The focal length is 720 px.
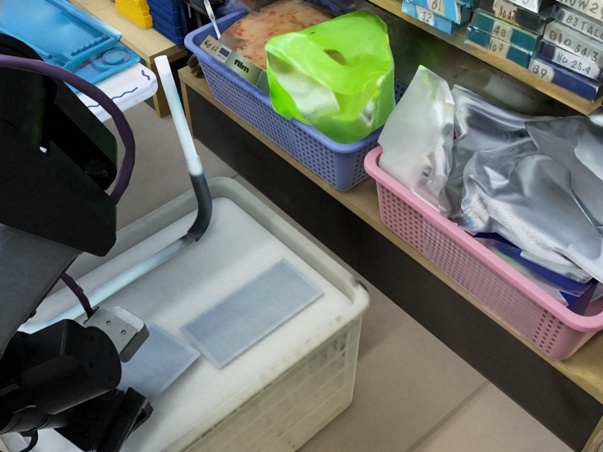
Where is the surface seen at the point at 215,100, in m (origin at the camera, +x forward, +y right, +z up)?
(1.286, -0.155, 0.226)

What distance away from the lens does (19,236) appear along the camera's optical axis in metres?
0.445

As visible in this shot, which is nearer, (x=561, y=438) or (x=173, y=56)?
(x=561, y=438)

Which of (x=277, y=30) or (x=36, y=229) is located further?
(x=277, y=30)

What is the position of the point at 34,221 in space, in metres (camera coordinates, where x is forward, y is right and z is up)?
(0.420, -0.156, 0.003)

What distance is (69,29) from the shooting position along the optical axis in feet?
2.872

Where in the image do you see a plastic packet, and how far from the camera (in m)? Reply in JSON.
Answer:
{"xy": [583, 278], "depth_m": 0.880}

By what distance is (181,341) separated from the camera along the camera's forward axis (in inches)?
32.95

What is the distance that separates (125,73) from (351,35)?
339mm

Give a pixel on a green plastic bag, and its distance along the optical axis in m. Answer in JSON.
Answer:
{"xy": [328, 77], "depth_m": 0.976}

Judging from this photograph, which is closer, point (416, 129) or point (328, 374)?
point (328, 374)

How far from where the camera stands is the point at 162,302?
0.893 m

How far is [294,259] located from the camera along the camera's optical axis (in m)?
0.939

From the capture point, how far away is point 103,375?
595 millimetres

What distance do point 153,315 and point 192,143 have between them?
8.75 inches

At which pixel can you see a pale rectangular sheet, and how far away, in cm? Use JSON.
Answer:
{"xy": [246, 321], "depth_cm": 86.4}

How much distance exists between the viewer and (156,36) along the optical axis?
4.721ft

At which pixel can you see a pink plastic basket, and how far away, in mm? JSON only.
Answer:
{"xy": [450, 243], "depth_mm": 934}

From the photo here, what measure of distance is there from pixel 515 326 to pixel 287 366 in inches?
12.53

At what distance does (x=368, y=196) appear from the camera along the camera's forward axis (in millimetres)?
1107

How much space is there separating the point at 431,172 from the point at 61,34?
0.502m
